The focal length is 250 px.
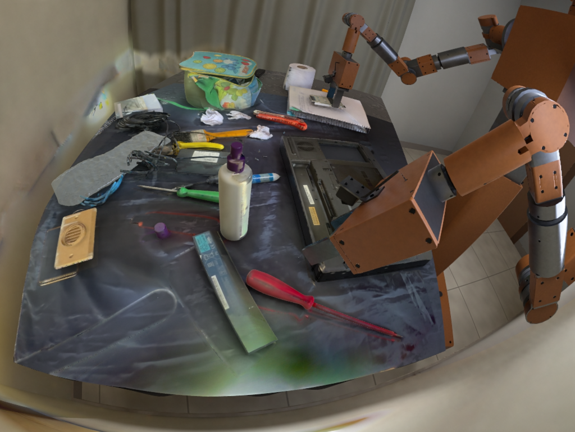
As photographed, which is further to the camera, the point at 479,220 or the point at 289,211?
the point at 479,220

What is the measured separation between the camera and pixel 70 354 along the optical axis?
0.222m

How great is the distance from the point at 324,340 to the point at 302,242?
6.83 inches

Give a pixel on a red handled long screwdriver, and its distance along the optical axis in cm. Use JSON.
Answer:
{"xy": [265, 280], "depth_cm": 34.2}

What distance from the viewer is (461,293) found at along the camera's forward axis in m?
1.288

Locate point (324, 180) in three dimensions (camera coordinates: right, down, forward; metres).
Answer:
(0.073, -0.070, 0.490)

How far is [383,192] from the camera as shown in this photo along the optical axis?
243mm

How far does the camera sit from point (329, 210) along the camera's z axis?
0.449m

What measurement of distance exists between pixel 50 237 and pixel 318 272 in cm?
50.7

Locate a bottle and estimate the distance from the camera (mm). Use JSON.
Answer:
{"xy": [236, 207], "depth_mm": 348}

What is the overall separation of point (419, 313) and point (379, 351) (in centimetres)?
10.8

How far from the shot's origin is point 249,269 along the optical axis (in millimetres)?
381

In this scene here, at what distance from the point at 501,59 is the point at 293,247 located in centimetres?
73.7

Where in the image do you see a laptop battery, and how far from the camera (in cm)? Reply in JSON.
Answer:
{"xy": [206, 242], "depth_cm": 37.3}

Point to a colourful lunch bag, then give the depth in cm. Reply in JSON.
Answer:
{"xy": [212, 69], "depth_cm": 62.6}

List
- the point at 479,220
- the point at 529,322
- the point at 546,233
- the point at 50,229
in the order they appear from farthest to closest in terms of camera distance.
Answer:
the point at 479,220, the point at 50,229, the point at 529,322, the point at 546,233

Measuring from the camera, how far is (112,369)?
9.16 inches

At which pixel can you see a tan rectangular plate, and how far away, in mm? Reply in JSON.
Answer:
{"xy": [71, 247], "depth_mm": 303}

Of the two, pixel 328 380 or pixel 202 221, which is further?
pixel 202 221

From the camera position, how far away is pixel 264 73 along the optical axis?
1.048 m

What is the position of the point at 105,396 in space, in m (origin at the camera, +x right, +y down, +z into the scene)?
(-0.747, 0.740, 0.643)

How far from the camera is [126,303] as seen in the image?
30.0cm
